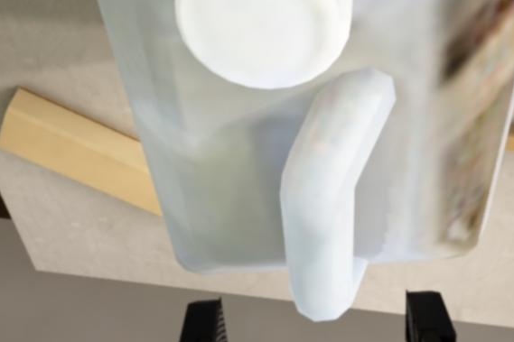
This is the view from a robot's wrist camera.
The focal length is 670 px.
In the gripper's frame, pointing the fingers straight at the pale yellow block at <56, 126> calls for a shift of 173 mm left and 84 mm down.
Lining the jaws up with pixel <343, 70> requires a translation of 8 mm right and 57 mm up.
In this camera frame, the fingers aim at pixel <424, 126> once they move up.
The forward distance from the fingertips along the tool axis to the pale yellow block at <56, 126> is 311 mm.
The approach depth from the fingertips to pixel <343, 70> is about 33 mm.
